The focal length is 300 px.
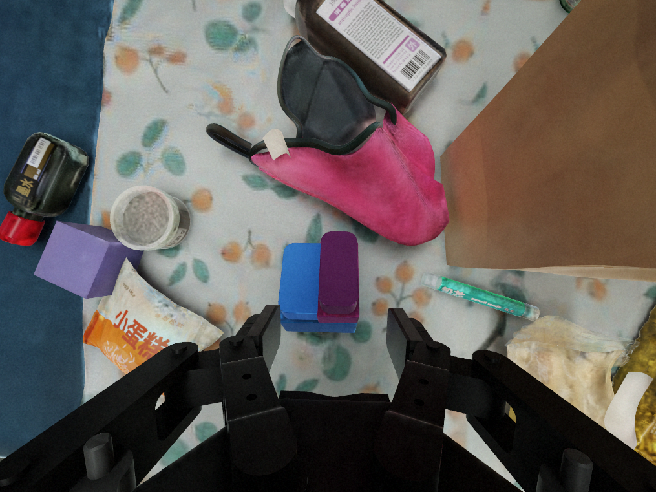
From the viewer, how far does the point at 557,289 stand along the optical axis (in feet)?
0.94

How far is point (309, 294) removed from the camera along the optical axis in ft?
0.74

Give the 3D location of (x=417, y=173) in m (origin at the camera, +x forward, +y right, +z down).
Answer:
(0.254, 0.077, -0.062)

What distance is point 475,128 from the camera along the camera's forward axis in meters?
0.22

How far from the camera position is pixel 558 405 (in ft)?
0.26

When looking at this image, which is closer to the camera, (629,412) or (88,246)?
(629,412)

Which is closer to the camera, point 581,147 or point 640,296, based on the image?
point 581,147

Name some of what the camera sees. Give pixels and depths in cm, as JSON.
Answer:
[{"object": "blue toy brick", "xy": [293, 300], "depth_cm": 22.2}, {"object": "teal tube", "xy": [511, 309], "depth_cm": 27.3}, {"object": "purple cube", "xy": [72, 267], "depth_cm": 25.2}, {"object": "black bottle", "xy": [27, 187], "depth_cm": 27.7}, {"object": "purple toy brick", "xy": [339, 256], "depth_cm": 21.6}]

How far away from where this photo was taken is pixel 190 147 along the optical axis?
0.986 ft

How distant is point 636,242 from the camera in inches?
4.16

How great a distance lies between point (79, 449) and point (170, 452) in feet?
0.98

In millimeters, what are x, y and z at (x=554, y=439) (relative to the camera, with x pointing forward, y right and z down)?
(72, 55, 47)

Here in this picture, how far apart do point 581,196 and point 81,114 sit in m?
0.43

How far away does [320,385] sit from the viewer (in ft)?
0.95

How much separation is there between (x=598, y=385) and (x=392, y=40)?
0.32 metres

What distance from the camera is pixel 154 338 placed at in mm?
254

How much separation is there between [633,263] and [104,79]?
0.43 metres
